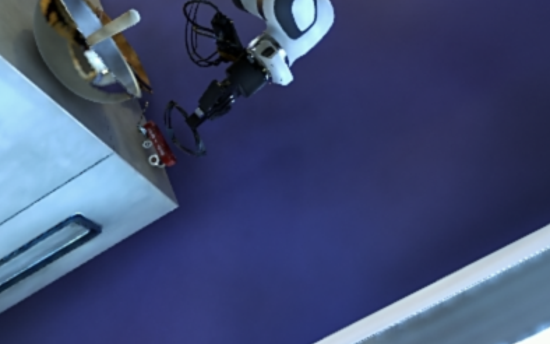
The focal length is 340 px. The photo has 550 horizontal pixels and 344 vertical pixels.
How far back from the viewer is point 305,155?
708 millimetres

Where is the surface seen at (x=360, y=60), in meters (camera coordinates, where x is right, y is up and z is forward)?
(0.177, 0.244, 0.785)

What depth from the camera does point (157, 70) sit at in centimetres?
92.9

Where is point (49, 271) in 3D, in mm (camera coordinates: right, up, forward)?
(-466, -207, 623)

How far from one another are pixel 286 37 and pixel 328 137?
214 mm

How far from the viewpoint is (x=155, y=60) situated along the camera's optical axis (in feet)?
3.12

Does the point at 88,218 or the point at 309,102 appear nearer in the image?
the point at 88,218

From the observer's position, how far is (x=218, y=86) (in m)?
0.61

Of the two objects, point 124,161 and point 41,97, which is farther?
point 124,161

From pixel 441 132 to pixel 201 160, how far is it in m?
0.47

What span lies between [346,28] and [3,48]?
0.72m

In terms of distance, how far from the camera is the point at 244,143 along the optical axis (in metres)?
0.75

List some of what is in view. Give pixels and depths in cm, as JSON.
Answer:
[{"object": "red toy wagon", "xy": [151, 127], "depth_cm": 64.1}, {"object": "silver bowl", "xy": [69, 18], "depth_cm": 36.0}]

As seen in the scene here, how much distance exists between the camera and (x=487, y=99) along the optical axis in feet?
2.25

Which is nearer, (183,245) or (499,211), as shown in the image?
(499,211)

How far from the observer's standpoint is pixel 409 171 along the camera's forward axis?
25.73 inches

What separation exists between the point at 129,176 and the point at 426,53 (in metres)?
0.64

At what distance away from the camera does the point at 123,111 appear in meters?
0.66
